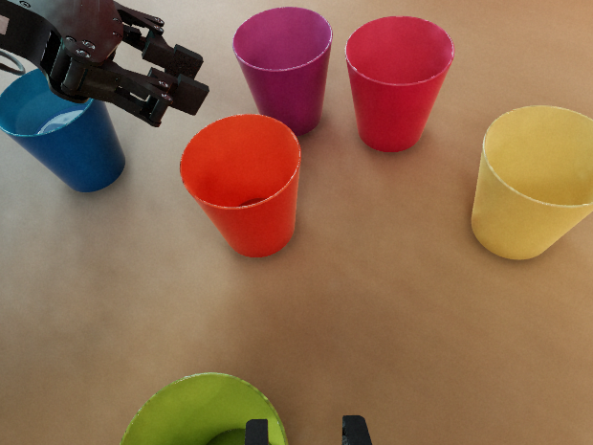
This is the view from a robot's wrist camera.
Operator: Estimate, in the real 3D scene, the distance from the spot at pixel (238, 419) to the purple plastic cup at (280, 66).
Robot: Just about 11.1 in.
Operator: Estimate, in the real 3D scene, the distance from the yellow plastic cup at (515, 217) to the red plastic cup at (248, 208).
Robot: Just about 6.1 in.
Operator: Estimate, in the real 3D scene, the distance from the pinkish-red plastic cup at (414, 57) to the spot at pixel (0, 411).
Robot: Just about 15.0 in.
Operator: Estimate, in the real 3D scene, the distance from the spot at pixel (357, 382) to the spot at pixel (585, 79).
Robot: Just about 12.9 in.
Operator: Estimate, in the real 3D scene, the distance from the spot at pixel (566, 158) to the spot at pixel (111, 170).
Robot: Just about 13.0 in.
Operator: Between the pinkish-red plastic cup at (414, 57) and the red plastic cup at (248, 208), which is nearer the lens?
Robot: It looks like the red plastic cup is nearer.
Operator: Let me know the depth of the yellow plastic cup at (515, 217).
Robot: 10.7 in, roughly.
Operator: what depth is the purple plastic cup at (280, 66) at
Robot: Estimated at 15.7 in.
